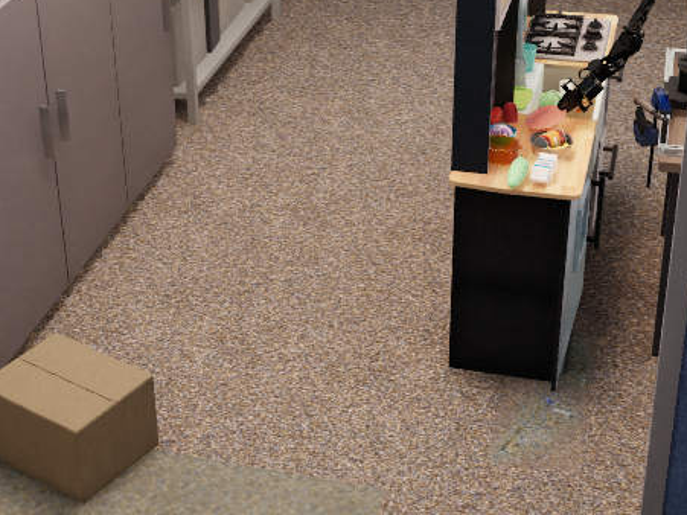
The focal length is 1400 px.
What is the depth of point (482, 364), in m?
3.345
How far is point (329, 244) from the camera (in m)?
3.929
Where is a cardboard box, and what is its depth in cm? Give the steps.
Position in the image: (79, 412)
Edge pixels: (35, 477), (100, 352)
Apparent span = √((100 − 35)² + (477 − 352)²) = 141 px
Actual span ≈ 31.2 cm
Distance from the camera = focal length × actual span ÷ apparent span = 1400 × 31.2 ÷ 141 = 309.8 cm
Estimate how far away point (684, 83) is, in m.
3.328
